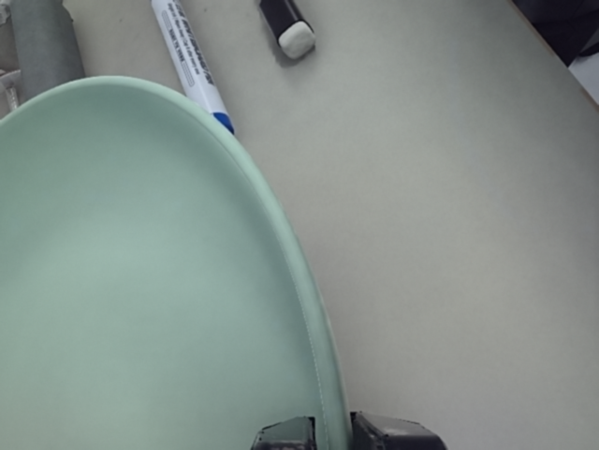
How far away from the viewer does point [298, 136] sit? (in m) -> The depth is 0.189 m.
I'd like the distance from the camera to point [4, 54]. (in m) -> The camera is 0.304 m from point [4, 54].
Distance from point [4, 54] to point [298, 136]? (in m) -> It comes to 0.227 m.
